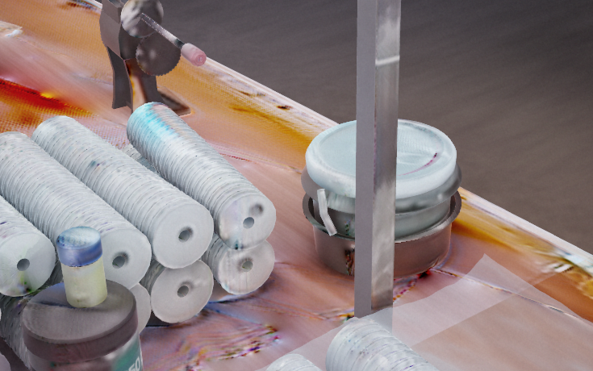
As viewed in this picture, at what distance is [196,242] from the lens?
105.8cm

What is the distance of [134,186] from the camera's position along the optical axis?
1.074 metres

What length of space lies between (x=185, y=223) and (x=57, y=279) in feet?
0.455

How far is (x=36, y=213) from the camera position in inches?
42.07

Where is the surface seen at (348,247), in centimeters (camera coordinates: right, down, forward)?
(5.0, 5.9, 113.0)

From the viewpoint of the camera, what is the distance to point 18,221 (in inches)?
40.76

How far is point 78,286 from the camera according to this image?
0.943 m

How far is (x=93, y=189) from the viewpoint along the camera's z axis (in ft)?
3.630

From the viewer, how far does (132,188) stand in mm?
1073

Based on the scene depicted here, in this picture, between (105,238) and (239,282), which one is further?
(239,282)

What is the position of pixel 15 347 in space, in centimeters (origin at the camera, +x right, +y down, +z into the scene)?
(-24.2, 13.9, 102.0)

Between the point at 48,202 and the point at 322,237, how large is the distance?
0.267 m

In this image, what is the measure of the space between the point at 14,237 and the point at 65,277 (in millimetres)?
91

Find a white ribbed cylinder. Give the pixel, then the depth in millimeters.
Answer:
(198, 178), 1114 millimeters

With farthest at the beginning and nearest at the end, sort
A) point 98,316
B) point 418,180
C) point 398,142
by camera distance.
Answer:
1. point 398,142
2. point 418,180
3. point 98,316

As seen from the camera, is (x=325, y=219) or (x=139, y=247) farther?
(x=325, y=219)

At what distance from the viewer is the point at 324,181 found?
1.113 metres

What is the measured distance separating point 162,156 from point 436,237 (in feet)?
0.931
